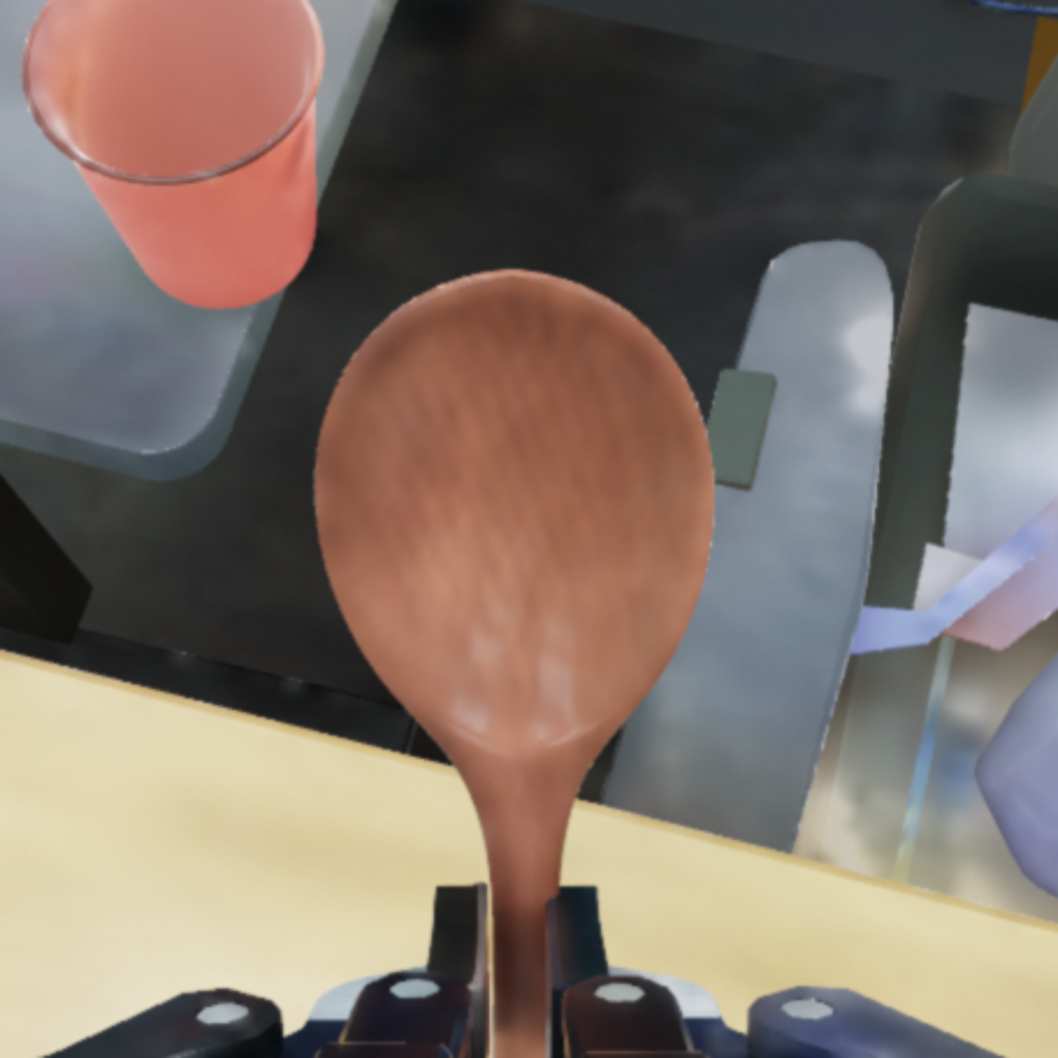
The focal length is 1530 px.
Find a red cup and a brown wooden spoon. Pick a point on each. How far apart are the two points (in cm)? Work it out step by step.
Red cup: at (158, 82), depth ≈ 46.2 cm
Brown wooden spoon: at (474, 558), depth ≈ 17.9 cm
Difference across the image ≈ 18.5 cm
Depth difference = 46.2 - 17.9 = 28.3 cm
Distance = √(difference across the image² + depth difference²) = √(18.5² + 28.3²) = 33.8 cm
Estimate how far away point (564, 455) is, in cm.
17.0
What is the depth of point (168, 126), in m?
0.477
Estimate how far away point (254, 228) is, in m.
0.438
